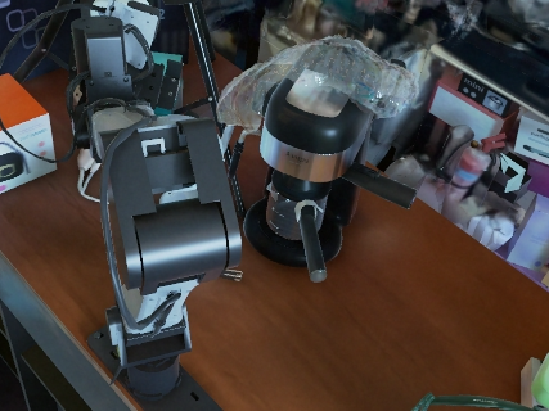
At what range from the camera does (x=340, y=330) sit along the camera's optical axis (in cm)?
93.3

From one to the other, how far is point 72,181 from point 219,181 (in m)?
0.61

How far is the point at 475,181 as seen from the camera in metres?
2.03

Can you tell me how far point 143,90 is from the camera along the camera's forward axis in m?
0.88

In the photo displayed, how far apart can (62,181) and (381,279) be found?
52.7cm

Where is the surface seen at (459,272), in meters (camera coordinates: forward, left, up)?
(1.036, -0.287, -0.105)

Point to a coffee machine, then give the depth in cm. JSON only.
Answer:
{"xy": [295, 213], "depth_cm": 95.9}

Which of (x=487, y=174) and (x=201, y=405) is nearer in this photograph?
(x=201, y=405)

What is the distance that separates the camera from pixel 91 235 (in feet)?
3.28

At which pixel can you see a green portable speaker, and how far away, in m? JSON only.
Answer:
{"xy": [478, 401], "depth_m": 0.750}

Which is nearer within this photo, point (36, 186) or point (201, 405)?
point (201, 405)

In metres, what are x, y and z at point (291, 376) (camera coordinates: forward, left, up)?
(0.873, -0.022, -0.224)

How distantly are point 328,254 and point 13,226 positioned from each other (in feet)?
1.55

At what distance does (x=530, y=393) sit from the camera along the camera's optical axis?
0.86 m

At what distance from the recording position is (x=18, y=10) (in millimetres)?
1148

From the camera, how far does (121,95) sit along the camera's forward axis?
760 millimetres

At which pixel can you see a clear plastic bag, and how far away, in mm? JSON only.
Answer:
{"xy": [318, 57], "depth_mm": 841}

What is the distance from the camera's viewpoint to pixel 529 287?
40.65 inches

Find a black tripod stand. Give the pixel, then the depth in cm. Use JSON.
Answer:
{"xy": [199, 39], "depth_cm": 94.6}

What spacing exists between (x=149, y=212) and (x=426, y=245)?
0.66 metres

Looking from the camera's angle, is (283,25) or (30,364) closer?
(30,364)
